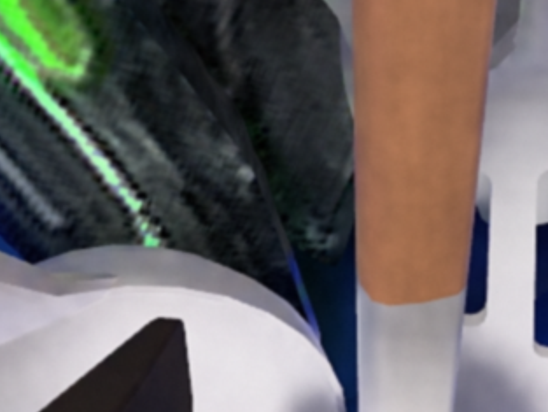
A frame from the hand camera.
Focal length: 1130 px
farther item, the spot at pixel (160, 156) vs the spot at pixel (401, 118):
the spot at pixel (160, 156)
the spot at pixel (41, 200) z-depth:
19.1cm
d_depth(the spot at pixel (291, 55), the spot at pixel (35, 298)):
4.0cm
